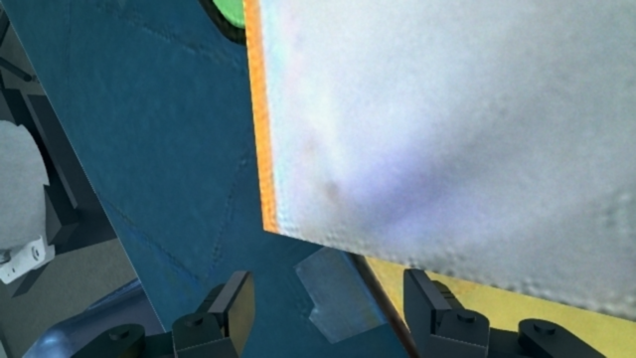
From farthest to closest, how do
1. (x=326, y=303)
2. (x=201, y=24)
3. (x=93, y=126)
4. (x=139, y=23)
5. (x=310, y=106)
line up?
(x=93, y=126) > (x=139, y=23) > (x=201, y=24) > (x=326, y=303) > (x=310, y=106)

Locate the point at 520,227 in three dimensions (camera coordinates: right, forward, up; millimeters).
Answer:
(66, 119, -16)

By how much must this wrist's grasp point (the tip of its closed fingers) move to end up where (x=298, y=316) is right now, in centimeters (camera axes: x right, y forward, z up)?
(-1.7, 8.5, -4.2)

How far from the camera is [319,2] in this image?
0.139 metres

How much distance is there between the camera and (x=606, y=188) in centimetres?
10.4

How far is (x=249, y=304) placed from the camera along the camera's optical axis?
142 millimetres

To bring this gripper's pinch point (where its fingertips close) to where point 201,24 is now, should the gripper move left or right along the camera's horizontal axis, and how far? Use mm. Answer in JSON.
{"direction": "left", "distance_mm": 82}

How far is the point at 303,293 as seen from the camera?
0.228 meters

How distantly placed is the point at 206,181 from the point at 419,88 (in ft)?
0.593

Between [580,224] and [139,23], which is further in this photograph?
[139,23]

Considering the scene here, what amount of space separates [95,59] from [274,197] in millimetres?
243

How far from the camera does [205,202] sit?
26.4 cm

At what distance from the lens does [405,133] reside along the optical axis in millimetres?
132

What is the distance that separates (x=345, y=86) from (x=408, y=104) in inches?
1.05

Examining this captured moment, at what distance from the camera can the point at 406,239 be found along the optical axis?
14.2 centimetres

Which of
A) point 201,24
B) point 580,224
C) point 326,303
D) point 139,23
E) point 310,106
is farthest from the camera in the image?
point 139,23

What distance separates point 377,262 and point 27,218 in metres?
0.363

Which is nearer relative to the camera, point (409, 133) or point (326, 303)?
point (409, 133)

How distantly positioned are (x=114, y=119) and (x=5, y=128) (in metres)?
0.160

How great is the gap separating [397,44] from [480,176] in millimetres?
54

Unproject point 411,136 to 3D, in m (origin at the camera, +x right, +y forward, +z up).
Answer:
(0.034, 0.131, 0.015)

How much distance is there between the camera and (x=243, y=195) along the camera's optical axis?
0.243 m

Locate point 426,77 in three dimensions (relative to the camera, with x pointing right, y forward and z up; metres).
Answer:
(0.037, 0.123, 0.035)

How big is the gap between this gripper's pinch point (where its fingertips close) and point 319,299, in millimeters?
79

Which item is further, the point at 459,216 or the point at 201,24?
the point at 201,24

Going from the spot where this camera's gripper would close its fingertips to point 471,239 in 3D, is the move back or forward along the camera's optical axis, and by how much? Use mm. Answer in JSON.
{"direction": "back", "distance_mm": 19}

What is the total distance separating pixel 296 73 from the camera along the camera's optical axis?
15.2cm
